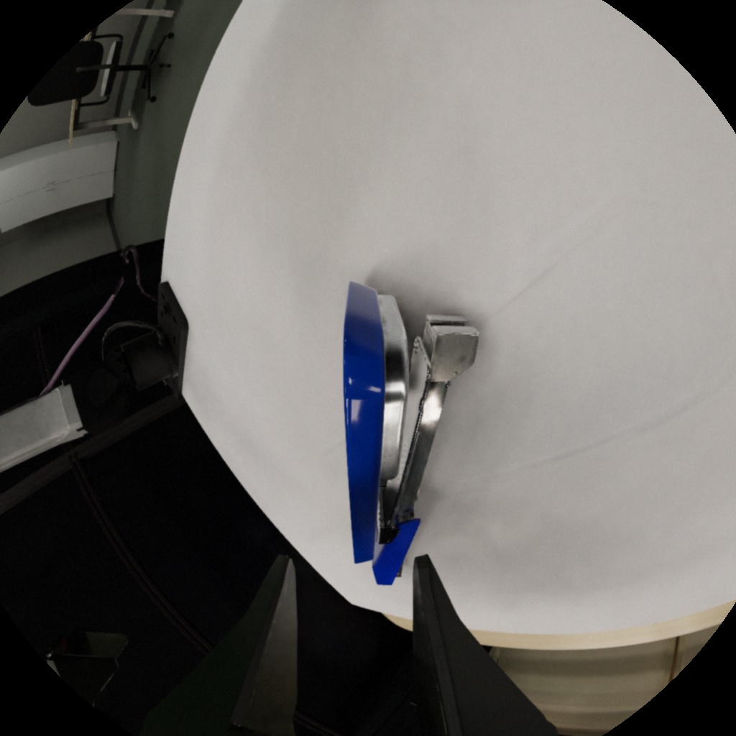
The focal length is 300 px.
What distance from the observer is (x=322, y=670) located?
2.541 ft

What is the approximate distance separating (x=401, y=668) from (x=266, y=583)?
129.2cm

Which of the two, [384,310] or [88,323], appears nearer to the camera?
[384,310]

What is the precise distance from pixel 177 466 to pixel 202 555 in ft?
1.250

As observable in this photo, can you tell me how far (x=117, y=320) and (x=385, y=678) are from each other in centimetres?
206.5

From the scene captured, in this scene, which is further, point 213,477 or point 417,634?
point 213,477

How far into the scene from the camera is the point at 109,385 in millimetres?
235

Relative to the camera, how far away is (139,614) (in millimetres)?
610

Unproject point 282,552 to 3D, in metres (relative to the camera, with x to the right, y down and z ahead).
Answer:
(-0.347, 0.752, 1.034)

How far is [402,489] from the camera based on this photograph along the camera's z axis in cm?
11.8

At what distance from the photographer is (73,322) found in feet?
3.157

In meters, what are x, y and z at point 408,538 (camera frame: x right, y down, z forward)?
(0.022, 0.093, 0.144)

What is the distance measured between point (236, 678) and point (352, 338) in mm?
94

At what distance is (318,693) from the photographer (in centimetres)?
69.5

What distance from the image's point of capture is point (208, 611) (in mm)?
744

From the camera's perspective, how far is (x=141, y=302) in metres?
1.241

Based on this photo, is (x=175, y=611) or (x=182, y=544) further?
(x=182, y=544)

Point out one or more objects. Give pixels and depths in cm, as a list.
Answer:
- blue stapler [407,428]: 11.3 cm
